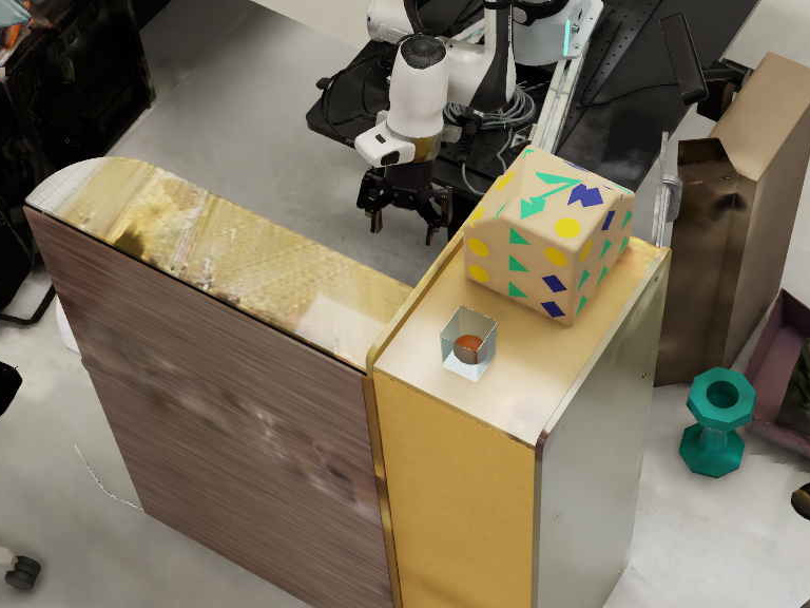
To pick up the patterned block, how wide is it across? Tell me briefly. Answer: 0.7 feet
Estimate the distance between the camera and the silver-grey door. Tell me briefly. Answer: Approximately 7.9 feet.
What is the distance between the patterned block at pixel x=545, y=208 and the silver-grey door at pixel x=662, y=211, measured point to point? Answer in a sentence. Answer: The distance is about 1.1 feet.
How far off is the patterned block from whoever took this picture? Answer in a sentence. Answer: The patterned block sits about 7.0 feet away.
